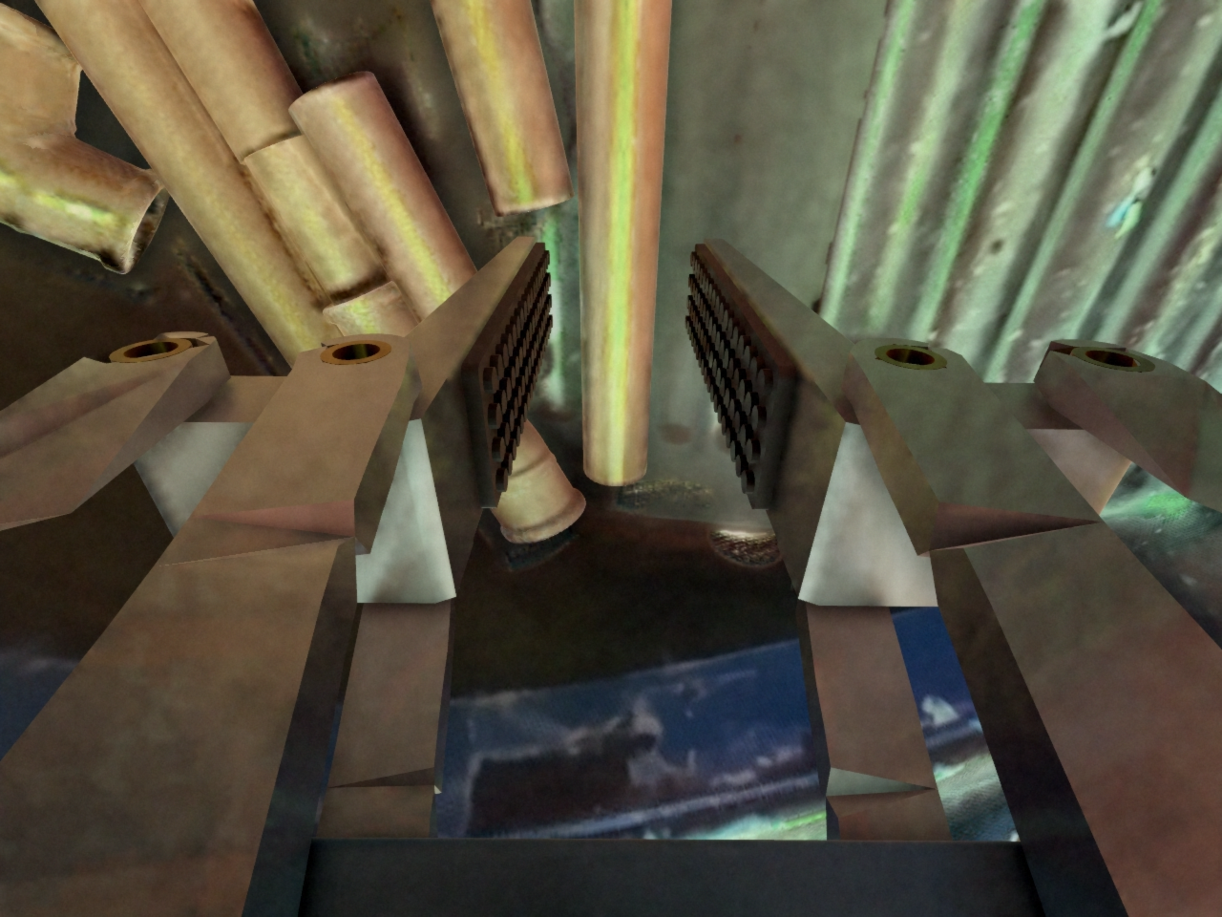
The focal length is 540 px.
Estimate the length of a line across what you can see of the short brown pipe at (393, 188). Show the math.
Real span: about 2.0 cm
Edges: (351, 214), (424, 170)
Apparent span = sqrt((424 - 351)^2 + (214 - 170)^2) = 85 px
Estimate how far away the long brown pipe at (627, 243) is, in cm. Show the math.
Real span: about 1.9 cm
Edges: (578, 243), (658, 243)
Apparent span = 658 - 578 = 80 px
Distance from the camera = focal length * real span / apparent span = 540 * 1.9 / 80 = 12.8 cm
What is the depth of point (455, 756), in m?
0.127
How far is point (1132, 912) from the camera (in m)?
0.015
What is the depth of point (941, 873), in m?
0.020
